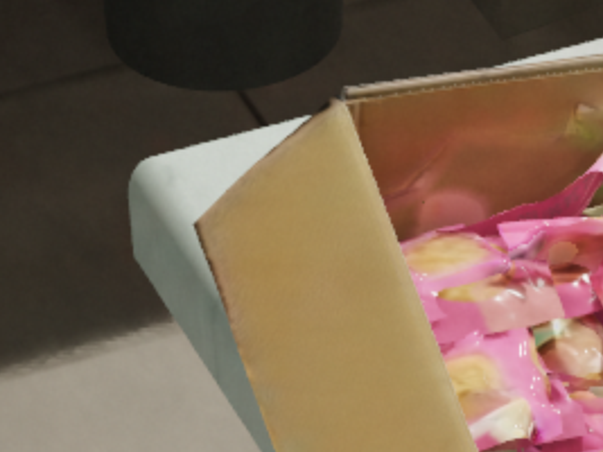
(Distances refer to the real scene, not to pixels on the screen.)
How far is the spot at x=242, y=236 away from the spot at x=373, y=360?
0.2 metres

How far is the spot at x=520, y=138 away from the spot at x=403, y=319?
0.3 metres

How far is the spot at x=588, y=344 away from the spot at x=394, y=166?
0.2 metres

Tell me the distance from the viewpoint to the spot at x=242, y=236.
3.8 metres

For this image, determine the depth of the spot at x=588, y=344.
3.8 metres

distance from camera to the spot at x=373, y=360?
3.6 metres

